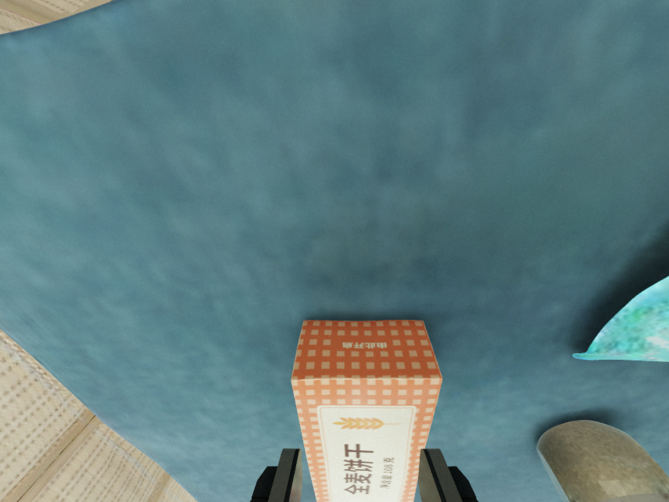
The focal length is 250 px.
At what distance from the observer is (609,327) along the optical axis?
150 millimetres

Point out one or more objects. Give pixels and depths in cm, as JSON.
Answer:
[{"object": "clear jar", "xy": [602, 494], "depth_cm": 17.1}, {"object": "orange biscuit box", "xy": [366, 442], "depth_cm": 16.5}]

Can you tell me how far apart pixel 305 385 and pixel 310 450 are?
0.235ft

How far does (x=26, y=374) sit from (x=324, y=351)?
716mm

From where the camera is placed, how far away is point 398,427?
0.156m

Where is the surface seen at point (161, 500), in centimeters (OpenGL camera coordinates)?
(-61.6, -90.7, -89.6)

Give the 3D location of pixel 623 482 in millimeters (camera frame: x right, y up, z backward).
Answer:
(224, -176, -169)

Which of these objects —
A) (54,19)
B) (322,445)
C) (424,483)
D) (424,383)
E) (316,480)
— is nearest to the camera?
(424,483)

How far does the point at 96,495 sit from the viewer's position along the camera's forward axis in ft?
2.204

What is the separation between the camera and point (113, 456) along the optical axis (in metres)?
0.734

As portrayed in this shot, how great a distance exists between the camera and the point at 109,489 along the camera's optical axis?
706 millimetres

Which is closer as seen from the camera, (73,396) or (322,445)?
(322,445)

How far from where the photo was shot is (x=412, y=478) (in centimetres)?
18.6

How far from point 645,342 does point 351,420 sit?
0.197 metres

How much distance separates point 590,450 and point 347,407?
22.3cm

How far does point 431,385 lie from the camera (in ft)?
0.453

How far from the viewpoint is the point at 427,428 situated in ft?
0.513
